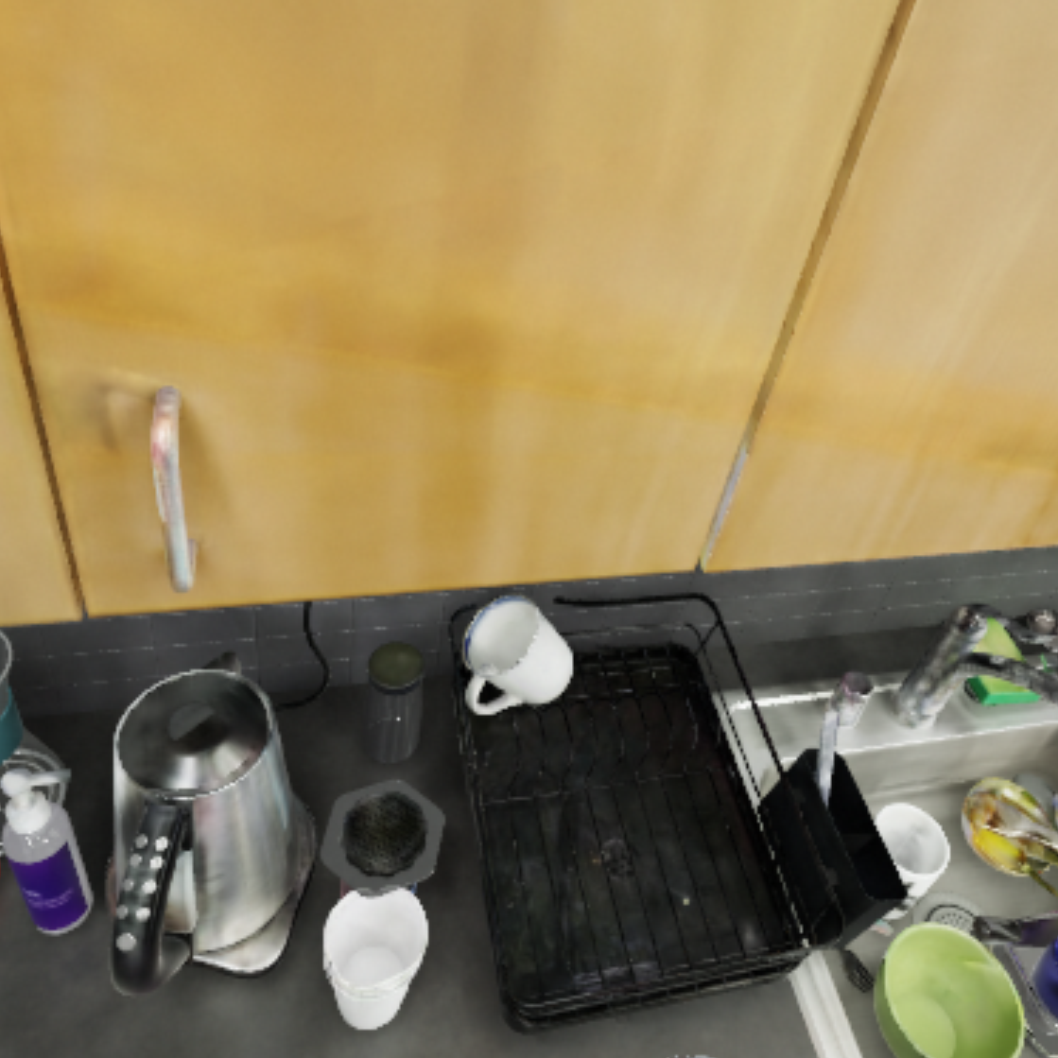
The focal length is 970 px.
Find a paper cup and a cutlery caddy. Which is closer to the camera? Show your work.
Paper cup: at (381, 934), depth ≈ 83.7 cm
Cutlery caddy: at (858, 832), depth ≈ 92.5 cm
Depths: 83.7 < 92.5
Answer: paper cup
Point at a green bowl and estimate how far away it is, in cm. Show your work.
Location: (962, 1036)
Endpoints: (897, 1057), (996, 959)
Apparent size = √((996 − 897)² + (1057 − 959)²) = 139 px
Actual size ≈ 15.0 cm
Distance = focal length × actual size / apparent size = 970 × 15.0 / 139 = 104.7 cm
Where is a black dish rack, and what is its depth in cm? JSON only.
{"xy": [648, 812], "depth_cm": 99.5}
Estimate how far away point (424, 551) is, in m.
0.531
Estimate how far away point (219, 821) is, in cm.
73.5
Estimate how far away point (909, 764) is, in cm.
118.5
